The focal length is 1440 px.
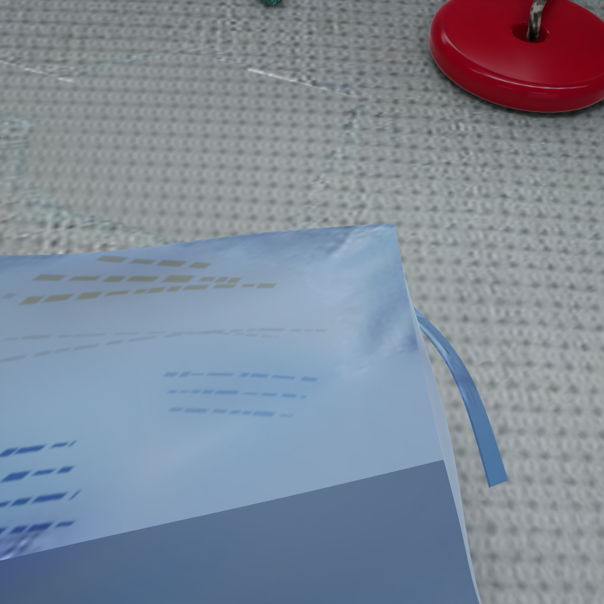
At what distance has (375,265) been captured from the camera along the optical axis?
0.474 m

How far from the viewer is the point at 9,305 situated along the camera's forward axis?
16.73 inches

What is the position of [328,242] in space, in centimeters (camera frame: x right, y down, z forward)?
(0.9, -2.0, 47.7)

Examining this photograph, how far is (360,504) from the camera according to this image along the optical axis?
15.93 inches

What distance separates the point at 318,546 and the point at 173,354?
0.070m

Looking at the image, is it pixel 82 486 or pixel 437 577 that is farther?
pixel 437 577

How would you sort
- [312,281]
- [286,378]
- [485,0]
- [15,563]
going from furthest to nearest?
1. [485,0]
2. [312,281]
3. [286,378]
4. [15,563]

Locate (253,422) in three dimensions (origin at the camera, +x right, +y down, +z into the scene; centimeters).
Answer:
(-1.4, 3.4, 40.8)

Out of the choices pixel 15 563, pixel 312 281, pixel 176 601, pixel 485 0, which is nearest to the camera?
pixel 15 563

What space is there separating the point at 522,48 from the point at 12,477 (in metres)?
0.414

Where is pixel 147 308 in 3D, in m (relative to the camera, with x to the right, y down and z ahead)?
(-0.047, 0.002, 0.434)

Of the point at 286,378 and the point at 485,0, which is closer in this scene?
the point at 286,378

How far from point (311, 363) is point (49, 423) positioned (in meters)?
0.082

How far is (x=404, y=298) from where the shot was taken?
0.466 meters

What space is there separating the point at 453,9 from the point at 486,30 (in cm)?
2.4

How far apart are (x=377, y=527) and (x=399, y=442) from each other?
2.5cm

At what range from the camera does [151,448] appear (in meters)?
0.394

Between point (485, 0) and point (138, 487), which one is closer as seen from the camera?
point (138, 487)

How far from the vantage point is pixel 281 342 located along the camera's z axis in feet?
1.425

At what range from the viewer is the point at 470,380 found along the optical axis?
48.3cm

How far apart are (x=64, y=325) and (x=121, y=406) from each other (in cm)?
3.5

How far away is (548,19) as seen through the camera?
731mm

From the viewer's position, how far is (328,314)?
1.475ft
